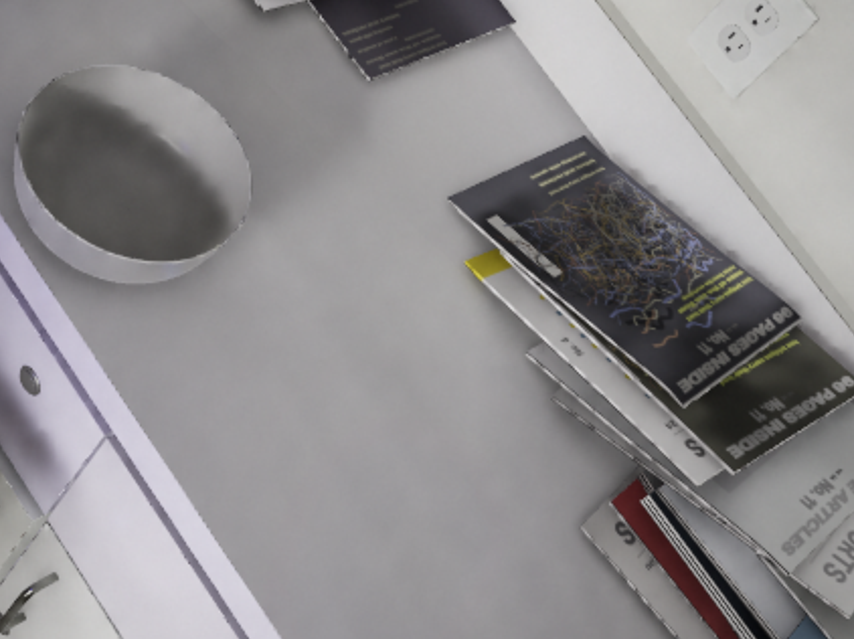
To pick up the white bowl at pixel (x=92, y=162), how wide is it across?
A: 2 cm
B: 8 cm
C: 17 cm
D: 4 cm
C: 17 cm
What's the distance to the white bowl at pixel (x=92, y=162) from the camera position?
A: 104 cm
B: 58 cm
A: 104 cm
how far is it the dark magazine at pixel (x=767, y=389) to the white bowl at pixel (x=92, y=162)
A: 33 cm
B: 58 cm
B: 58 cm
Depth to the dark magazine at pixel (x=767, y=389), please.
A: 235 cm
B: 470 cm
C: 943 cm
D: 117 cm
D: 117 cm
